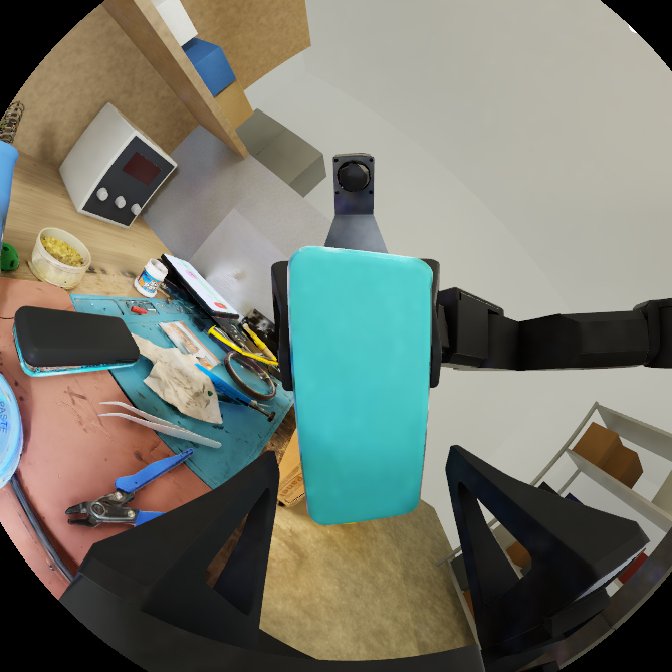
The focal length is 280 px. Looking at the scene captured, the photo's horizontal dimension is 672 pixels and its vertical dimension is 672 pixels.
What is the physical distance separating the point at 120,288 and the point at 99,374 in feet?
0.517

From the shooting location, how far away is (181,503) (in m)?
0.141

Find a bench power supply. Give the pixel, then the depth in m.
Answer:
(105, 184), 0.273 m

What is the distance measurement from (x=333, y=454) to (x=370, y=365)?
1.36 inches

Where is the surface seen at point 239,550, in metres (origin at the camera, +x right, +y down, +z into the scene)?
(-0.033, 0.073, 0.071)

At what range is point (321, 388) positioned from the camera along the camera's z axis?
0.289 ft

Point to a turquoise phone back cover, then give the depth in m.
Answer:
(348, 374), 0.087 m

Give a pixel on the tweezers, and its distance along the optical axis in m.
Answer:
(185, 434), 0.188 m

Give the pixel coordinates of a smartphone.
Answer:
(203, 297)

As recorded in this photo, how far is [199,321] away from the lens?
1.223 ft

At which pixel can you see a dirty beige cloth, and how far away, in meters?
[174,382], 0.235 meters

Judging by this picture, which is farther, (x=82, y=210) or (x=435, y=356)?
(x=82, y=210)

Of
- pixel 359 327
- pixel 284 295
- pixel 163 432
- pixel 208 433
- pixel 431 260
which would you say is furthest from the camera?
pixel 208 433

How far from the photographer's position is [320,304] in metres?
0.085

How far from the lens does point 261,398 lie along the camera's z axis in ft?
1.149

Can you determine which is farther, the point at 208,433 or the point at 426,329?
the point at 208,433

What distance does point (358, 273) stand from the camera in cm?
8.3

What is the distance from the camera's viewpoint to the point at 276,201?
0.486 m

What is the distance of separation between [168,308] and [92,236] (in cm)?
16.5

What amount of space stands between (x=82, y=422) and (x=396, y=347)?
0.191 meters

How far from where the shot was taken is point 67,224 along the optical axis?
0.748ft

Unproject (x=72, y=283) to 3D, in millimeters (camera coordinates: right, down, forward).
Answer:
(-258, -45, 184)

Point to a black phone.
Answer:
(70, 333)
